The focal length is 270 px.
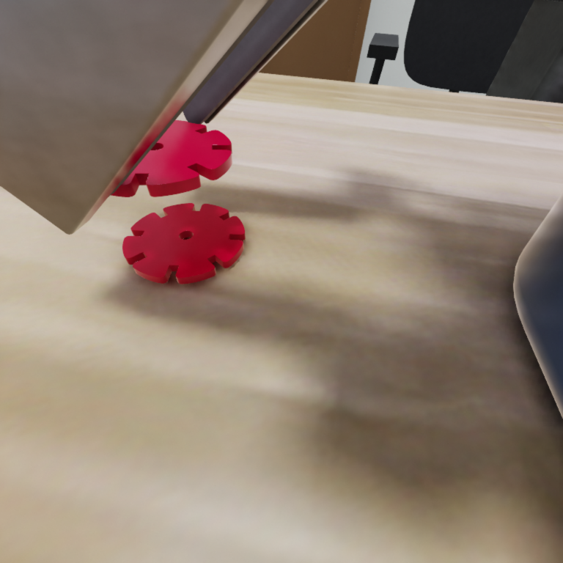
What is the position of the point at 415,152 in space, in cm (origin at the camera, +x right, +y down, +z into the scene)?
(6.2, -6.0, 12.5)

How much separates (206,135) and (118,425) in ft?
0.201

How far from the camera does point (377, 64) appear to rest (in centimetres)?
78.8

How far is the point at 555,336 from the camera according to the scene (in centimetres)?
4.6

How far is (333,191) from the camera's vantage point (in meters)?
0.099

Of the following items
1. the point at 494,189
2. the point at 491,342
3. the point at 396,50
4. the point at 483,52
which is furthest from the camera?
the point at 483,52

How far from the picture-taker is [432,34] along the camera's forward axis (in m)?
0.859

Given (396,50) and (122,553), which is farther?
(396,50)

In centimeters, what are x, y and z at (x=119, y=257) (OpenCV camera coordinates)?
(-4.3, -0.6, 7.2)

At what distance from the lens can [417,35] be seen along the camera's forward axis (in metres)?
0.868

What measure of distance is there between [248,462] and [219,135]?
66mm

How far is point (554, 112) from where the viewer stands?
0.585 ft

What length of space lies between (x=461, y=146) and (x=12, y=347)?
0.596ft

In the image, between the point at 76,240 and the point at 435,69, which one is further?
the point at 435,69

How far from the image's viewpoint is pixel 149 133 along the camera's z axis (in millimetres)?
25

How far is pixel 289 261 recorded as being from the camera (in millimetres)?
73

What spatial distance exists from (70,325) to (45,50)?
53 millimetres
